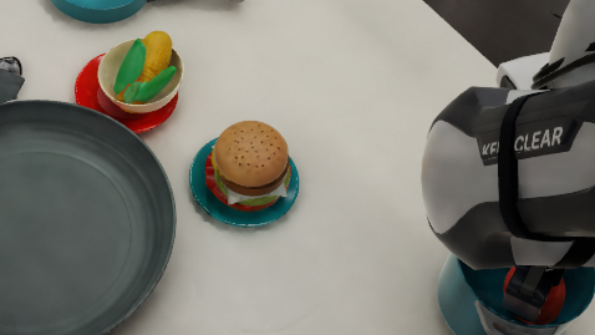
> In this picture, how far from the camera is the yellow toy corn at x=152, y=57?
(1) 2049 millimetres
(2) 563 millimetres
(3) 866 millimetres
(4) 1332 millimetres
3
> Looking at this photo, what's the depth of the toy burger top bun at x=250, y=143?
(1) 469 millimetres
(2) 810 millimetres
2
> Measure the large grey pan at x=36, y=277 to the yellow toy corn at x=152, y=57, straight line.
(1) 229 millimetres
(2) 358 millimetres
1
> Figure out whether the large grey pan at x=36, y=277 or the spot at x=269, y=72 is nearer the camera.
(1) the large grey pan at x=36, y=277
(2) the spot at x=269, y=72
1
